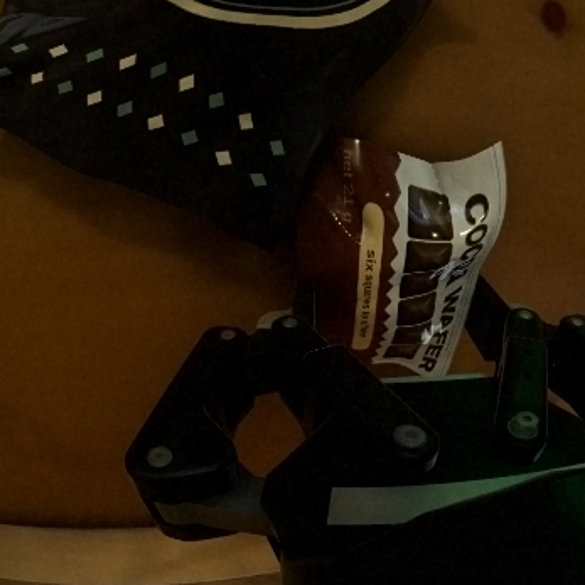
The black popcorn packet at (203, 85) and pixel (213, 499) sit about 9.9 cm from each other.
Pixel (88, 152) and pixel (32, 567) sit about 23.6 cm from each other.
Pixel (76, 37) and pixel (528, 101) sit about 18.1 cm from each other.
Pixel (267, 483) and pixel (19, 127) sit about 11.7 cm from each other.
